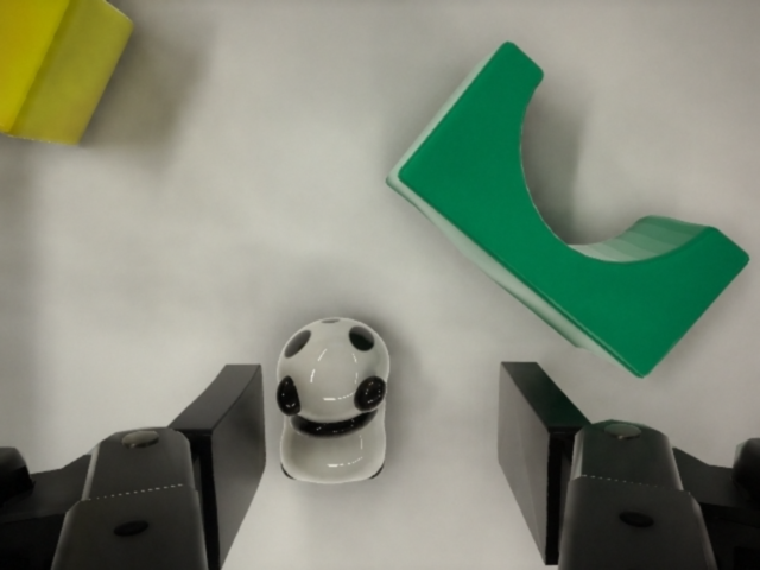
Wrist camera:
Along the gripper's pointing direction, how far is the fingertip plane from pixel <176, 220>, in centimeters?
Roughly 1.7 cm
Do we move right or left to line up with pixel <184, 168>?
Left
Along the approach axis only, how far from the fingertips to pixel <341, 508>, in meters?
Roughly 0.017 m
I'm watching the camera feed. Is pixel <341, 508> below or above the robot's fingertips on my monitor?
Below
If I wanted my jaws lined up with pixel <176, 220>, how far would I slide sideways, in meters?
Left by 0.045 m
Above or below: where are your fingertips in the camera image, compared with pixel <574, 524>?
Above
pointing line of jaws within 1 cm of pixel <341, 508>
No
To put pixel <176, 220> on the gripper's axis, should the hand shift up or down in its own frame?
Up
